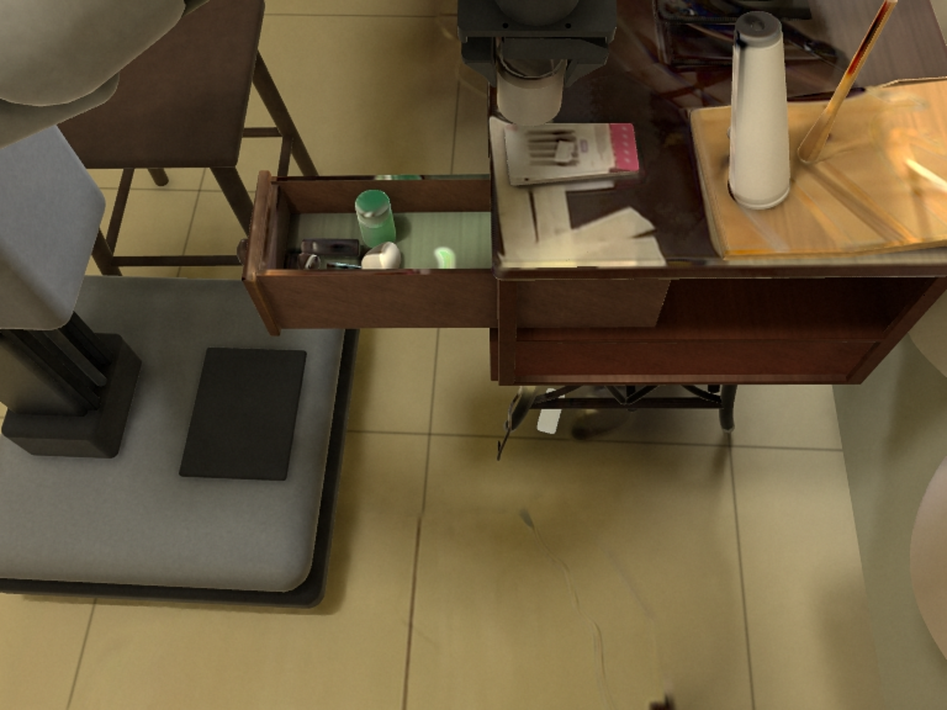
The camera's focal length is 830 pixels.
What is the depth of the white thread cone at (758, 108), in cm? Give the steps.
Actual size ~ 14.6 cm
Edge pixels: (758, 11), (758, 209)
Size in pixels = 209 - 11 = 198 px
Distance from the camera = focal length * actual size / size in pixels = 830 * 14.6 / 198 = 61.2 cm
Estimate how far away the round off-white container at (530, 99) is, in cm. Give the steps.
Actual size ~ 4.9 cm
Edge pixels: (497, 98), (560, 101)
Size in pixels = sqrt((560 - 497)**2 + (101 - 98)**2) = 63 px
Distance from the camera = focal length * actual size / size in pixels = 830 * 4.9 / 63 = 64.6 cm
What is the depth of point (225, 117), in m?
1.141
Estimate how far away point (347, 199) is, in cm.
74.7
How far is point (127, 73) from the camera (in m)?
1.185
